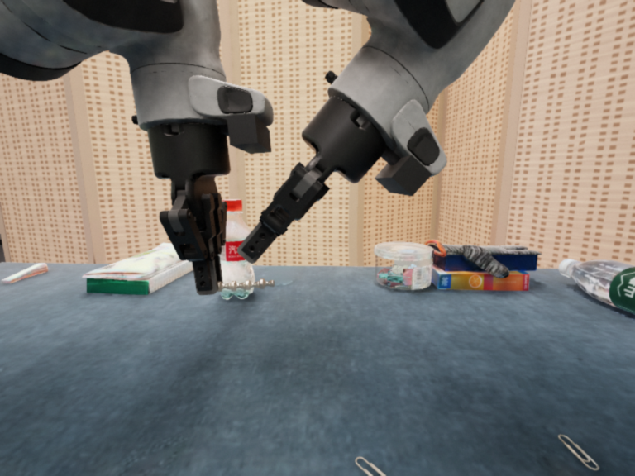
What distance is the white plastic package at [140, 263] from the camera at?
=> approx. 56.0 centimeters
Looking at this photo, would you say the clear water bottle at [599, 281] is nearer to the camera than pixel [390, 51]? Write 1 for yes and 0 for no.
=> 0
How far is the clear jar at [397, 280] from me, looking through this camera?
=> approx. 52.9 centimeters
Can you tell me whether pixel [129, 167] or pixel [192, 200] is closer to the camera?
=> pixel [192, 200]
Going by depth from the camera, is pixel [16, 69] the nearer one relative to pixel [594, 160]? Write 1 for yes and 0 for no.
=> 1
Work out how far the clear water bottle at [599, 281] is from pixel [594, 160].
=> approx. 57.4 centimeters
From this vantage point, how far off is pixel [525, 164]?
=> approx. 97.1 centimeters
